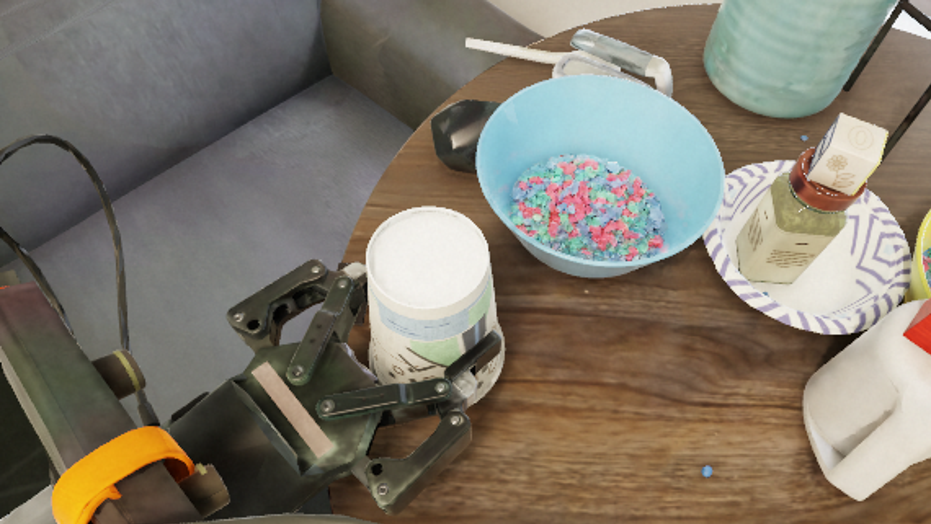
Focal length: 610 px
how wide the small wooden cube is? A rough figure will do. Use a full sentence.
Measured across, the small wooden cube comes to 4 cm.
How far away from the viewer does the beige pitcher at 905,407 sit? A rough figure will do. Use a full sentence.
The distance from the camera to the beige pitcher at 905,407 is 32 cm.
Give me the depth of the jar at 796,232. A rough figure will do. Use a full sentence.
The z-distance from the camera to the jar at 796,232 is 40 cm.
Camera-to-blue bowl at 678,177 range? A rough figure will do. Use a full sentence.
The estimated depth of the blue bowl at 678,177 from the camera is 47 cm.
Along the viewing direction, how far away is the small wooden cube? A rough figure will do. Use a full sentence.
Relative to the camera, the small wooden cube sits at a depth of 35 cm.
